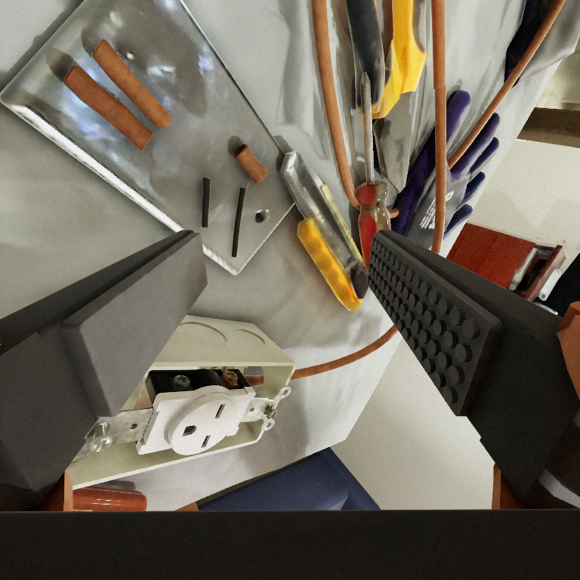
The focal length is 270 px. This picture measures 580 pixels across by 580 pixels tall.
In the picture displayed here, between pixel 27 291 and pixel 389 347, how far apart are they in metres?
0.35

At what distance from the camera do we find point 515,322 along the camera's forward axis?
4.0cm

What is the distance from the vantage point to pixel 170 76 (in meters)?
0.11

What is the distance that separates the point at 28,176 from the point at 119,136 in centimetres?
3.5

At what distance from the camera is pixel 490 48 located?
0.723 feet

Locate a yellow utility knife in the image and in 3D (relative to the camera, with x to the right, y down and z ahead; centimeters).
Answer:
(337, 242), at (3.3, -3.4, 19.4)

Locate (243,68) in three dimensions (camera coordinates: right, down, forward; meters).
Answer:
(-0.021, -0.101, 0.125)

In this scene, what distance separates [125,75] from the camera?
0.307 ft

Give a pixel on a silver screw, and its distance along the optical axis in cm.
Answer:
[98, 442], 9.7 cm

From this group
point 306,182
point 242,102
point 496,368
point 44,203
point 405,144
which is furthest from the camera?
point 405,144

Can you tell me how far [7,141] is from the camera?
9.3 cm

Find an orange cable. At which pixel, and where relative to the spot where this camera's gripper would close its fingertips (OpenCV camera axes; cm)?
(442, 172), offset (11.7, -7.5, 9.9)

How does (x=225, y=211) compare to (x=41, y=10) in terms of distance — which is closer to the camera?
(x=41, y=10)

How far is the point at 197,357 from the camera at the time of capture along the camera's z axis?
121mm

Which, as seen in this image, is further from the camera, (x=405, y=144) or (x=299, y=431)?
(x=299, y=431)

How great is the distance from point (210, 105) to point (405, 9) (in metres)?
0.12

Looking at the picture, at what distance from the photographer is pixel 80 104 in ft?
0.31

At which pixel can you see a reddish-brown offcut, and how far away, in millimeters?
(103, 59), 89 millimeters

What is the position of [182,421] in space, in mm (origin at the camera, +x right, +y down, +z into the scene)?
(-46, 56, 116)

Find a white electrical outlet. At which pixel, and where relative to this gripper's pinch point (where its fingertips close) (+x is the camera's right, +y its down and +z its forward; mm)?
(174, 412), offset (-48, 67, 9)

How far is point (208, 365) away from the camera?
0.12m

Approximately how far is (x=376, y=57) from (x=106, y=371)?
0.18 m
